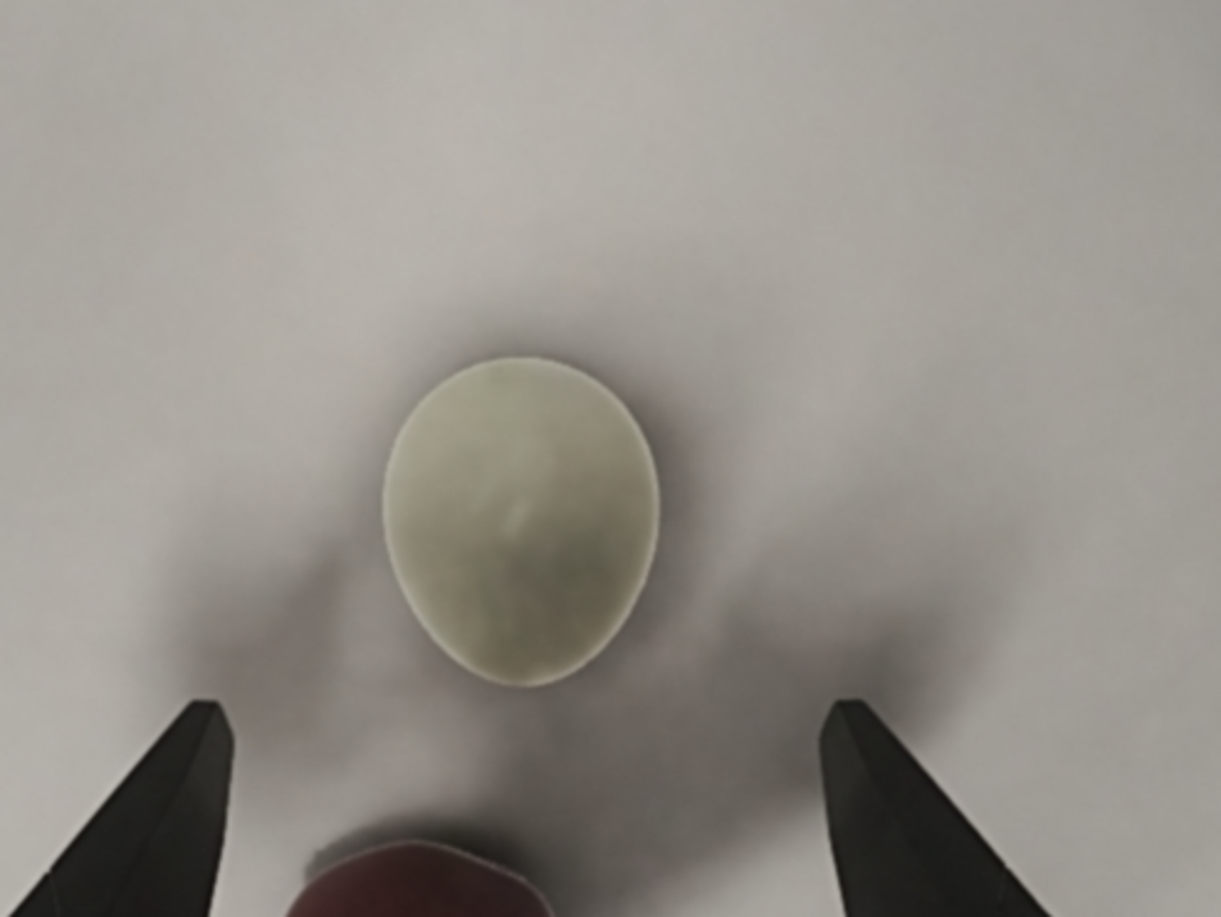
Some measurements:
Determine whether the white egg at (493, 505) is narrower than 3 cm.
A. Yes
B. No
B. No
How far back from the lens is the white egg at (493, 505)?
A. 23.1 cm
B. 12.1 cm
B. 12.1 cm
